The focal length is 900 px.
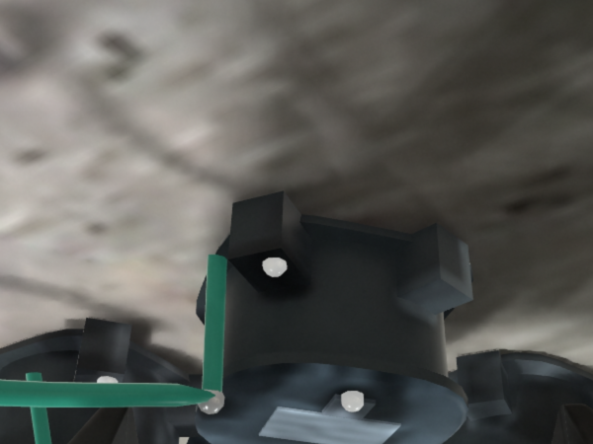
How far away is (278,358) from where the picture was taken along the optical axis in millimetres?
105

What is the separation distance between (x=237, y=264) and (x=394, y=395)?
0.081 feet

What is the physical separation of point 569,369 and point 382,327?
1.99 inches

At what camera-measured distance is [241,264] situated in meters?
0.109

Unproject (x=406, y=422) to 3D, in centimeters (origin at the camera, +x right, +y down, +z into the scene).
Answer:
(1.4, 2.6, 11.5)

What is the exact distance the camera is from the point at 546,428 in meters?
0.142

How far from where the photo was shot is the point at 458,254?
11.6 centimetres

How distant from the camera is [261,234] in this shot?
0.354ft

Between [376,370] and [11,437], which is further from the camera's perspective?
[11,437]

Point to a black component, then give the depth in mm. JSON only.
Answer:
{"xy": [340, 372], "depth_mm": 104}

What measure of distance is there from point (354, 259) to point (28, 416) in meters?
0.060

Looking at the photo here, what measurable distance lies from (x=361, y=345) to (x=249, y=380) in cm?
1.4

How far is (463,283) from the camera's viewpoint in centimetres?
11.4

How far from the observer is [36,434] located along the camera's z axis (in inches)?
4.99

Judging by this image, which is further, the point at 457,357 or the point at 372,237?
the point at 457,357

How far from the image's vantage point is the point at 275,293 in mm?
113

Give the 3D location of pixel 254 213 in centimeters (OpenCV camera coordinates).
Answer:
(-0.5, -0.1, 11.0)

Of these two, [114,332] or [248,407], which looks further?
[114,332]
